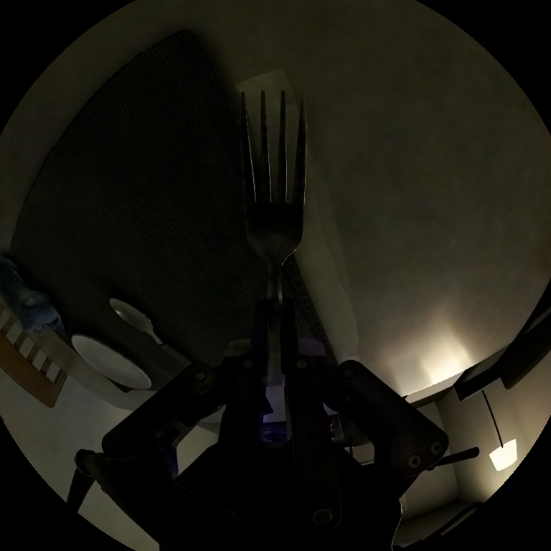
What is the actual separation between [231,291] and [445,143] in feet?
0.591

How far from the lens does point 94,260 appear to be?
0.134 metres

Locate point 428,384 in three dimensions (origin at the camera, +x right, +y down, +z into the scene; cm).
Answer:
(30.9, 22.1, 31.2)

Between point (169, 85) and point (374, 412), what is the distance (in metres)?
0.174

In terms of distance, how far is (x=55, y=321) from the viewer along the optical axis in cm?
16.5

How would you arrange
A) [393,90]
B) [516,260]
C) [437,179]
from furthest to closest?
[516,260]
[437,179]
[393,90]

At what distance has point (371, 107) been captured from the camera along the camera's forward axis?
8.0cm

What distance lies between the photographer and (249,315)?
0.545 feet

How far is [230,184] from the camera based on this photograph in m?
0.105

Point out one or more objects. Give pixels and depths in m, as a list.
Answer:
- chair (60, 374): 0.384 m
- white plate (109, 356): 0.229 m
- blue cloth napkin (36, 311): 0.135 m
- fork (279, 222): 0.090 m
- spoon (135, 316): 0.170 m

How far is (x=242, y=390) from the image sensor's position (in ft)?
0.225

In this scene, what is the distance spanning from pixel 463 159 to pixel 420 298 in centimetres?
12.3

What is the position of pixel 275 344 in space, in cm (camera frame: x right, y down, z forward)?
(0.0, 4.2, 12.7)

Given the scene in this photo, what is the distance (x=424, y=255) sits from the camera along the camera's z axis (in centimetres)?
13.5

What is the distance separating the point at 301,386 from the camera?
7.0 centimetres

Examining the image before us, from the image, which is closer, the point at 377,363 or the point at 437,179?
the point at 437,179

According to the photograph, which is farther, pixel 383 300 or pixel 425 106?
pixel 383 300

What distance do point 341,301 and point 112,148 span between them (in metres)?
0.195
